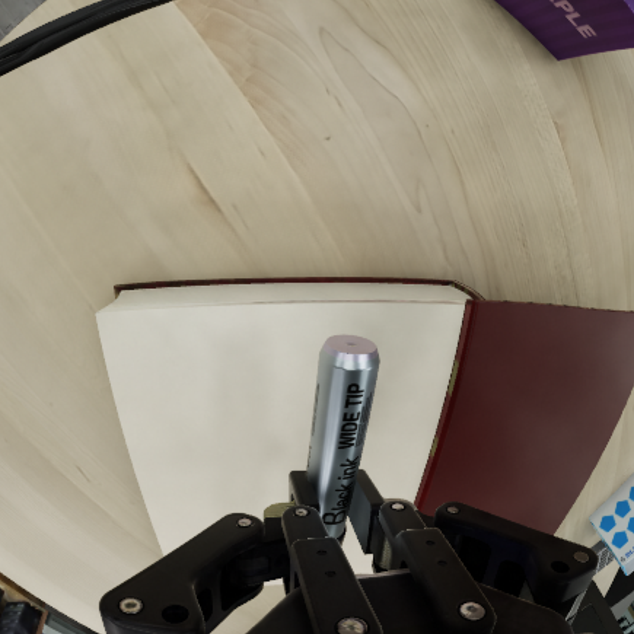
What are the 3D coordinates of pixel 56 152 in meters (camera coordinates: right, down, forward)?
(-0.133, -0.093, 0.157)

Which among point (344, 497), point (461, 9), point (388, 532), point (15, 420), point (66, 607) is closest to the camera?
point (388, 532)

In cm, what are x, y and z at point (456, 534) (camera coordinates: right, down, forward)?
(4.8, 6.9, 10.5)

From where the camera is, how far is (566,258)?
0.758 feet

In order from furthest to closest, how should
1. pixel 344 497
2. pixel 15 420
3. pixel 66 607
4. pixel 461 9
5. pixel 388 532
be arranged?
pixel 66 607
pixel 15 420
pixel 461 9
pixel 344 497
pixel 388 532

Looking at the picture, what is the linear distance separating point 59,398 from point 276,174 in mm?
193

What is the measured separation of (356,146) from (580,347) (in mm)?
183

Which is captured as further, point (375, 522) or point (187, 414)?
point (187, 414)

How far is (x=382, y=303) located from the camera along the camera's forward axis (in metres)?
0.179

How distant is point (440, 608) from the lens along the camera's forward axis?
60 mm

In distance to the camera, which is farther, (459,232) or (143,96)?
(459,232)

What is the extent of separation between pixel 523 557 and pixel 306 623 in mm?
68

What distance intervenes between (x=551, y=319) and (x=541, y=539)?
14.4 cm

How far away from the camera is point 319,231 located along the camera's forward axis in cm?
19.9

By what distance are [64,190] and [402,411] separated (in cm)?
22.1

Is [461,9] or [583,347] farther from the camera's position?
[583,347]

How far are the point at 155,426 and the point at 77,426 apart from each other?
82 mm

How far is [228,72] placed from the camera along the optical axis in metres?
0.162

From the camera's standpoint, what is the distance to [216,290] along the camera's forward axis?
0.616 ft

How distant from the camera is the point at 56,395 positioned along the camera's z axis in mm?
203

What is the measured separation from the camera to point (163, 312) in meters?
0.163

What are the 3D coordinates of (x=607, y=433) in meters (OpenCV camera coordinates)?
(0.248, 0.086, 0.248)

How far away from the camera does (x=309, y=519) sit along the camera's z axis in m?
0.105
